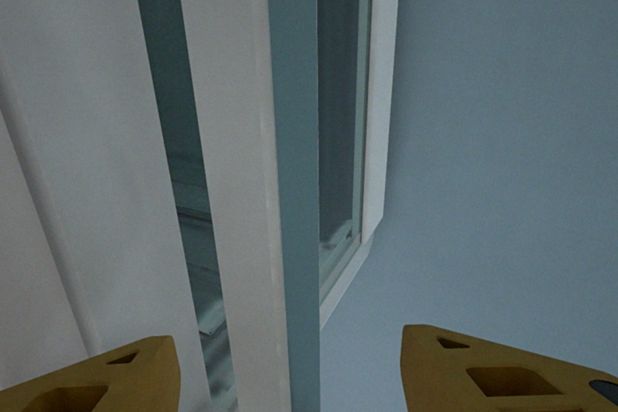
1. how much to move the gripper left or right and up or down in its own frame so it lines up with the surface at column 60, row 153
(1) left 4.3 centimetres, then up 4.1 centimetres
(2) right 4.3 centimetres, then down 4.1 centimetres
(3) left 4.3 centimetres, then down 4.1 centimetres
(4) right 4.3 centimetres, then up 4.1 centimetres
1
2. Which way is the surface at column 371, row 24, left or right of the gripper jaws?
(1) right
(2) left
1
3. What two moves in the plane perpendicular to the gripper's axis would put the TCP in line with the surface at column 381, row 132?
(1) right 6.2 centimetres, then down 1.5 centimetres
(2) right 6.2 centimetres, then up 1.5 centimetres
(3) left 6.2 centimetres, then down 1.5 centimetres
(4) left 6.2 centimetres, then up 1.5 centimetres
1
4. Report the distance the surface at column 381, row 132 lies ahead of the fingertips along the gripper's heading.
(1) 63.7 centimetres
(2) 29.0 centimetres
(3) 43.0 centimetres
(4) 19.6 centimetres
4
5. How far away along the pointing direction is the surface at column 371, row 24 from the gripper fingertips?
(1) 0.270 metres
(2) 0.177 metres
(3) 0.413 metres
2
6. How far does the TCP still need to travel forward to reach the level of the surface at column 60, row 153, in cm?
0.7 centimetres
